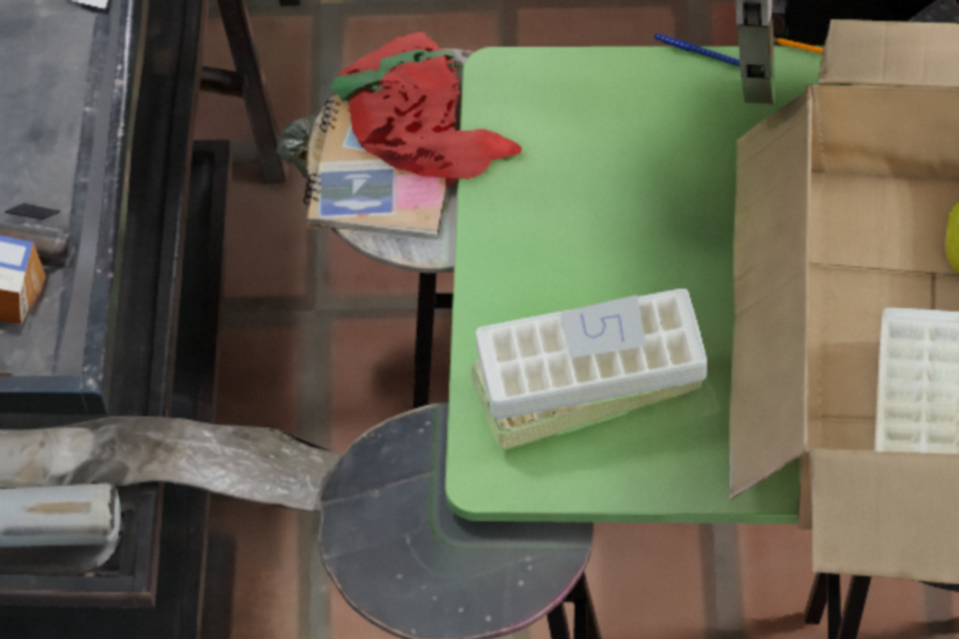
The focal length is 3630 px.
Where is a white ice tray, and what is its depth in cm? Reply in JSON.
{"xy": [525, 365], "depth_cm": 403.8}
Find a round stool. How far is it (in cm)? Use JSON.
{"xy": [499, 567], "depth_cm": 408.6}
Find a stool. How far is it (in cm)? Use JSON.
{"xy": [816, 602], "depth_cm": 468.0}
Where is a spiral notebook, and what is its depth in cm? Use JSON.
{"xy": [386, 196], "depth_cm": 434.5}
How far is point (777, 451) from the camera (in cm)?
393.8
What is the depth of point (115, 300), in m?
3.849
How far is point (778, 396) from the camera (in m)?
3.973
